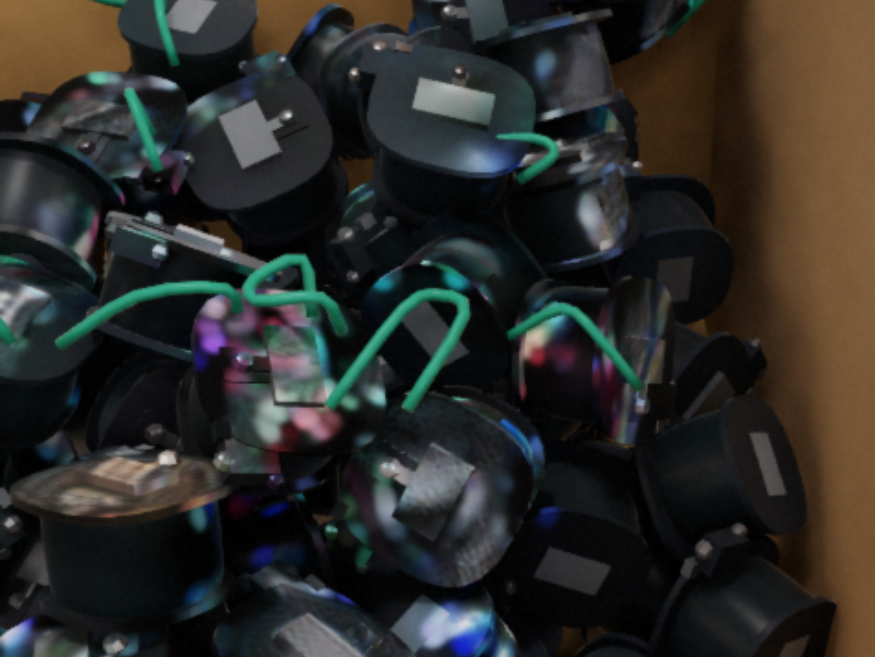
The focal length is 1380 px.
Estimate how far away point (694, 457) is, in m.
0.289
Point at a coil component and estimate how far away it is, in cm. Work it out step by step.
Pixel: (443, 153)
Edge pixels: (376, 142), (535, 108)
Apparent size = √((535 - 376)² + (142 - 108)²) = 163 px
True size ≈ 3.6 cm
Depth = focal length · true size / apparent size = 1380 · 3.6 / 163 = 30.5 cm
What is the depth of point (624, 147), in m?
0.320
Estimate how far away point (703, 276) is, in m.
0.346
